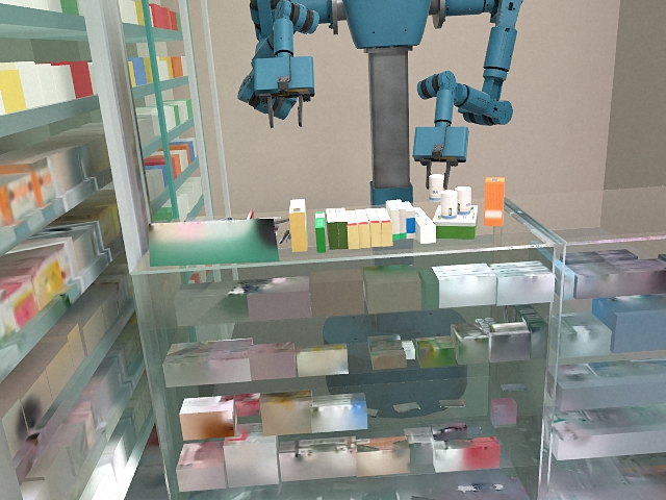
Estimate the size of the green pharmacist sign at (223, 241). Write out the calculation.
Physical size ~ 30.5 cm
Endpoints: (148, 244), (276, 239)
Size in the image = sqrt((276 - 148)**2 + (244 - 239)**2) = 128 px
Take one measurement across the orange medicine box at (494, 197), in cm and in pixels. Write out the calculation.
Physical size ~ 12.7 cm
Endpoints: (493, 225), (495, 177)
Size in the image = sqrt((495 - 493)**2 + (225 - 177)**2) = 48 px
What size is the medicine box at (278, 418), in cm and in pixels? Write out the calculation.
Physical size ~ 12.4 cm
Endpoints: (262, 420), (310, 416)
Size in the image = sqrt((310 - 262)**2 + (420 - 416)**2) = 48 px
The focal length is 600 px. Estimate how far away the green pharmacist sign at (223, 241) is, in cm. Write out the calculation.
Depth = focal length * physical size / size in the image = 600 * 30.5 / 128 = 143.0 cm
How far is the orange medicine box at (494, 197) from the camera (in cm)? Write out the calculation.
Depth = focal length * physical size / size in the image = 600 * 12.7 / 48 = 158.8 cm
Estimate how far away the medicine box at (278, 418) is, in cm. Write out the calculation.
Depth = focal length * physical size / size in the image = 600 * 12.4 / 48 = 155.0 cm
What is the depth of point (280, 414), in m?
1.52
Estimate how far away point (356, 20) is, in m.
1.87
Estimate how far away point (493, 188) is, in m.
1.54
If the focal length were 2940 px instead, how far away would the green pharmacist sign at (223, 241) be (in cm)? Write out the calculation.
Depth = focal length * physical size / size in the image = 2940 * 30.5 / 128 = 700.5 cm
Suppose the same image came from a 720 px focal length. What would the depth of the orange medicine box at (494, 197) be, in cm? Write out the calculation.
Depth = focal length * physical size / size in the image = 720 * 12.7 / 48 = 190.5 cm
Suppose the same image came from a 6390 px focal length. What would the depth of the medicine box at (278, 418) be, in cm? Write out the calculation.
Depth = focal length * physical size / size in the image = 6390 * 12.4 / 48 = 1650.8 cm
